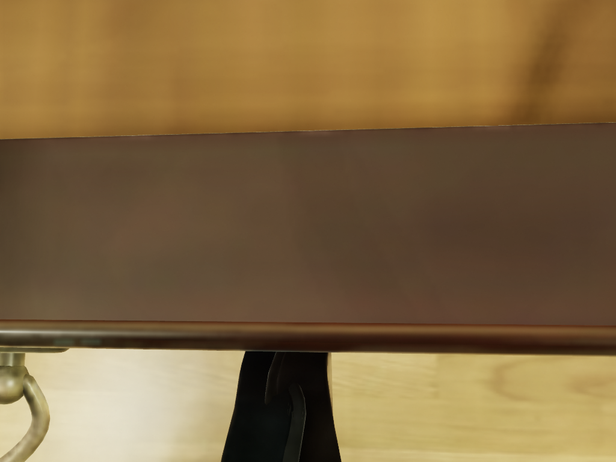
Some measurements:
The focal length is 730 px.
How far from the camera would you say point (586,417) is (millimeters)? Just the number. 796
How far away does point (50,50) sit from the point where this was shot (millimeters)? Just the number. 181
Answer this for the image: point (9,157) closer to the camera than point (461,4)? yes
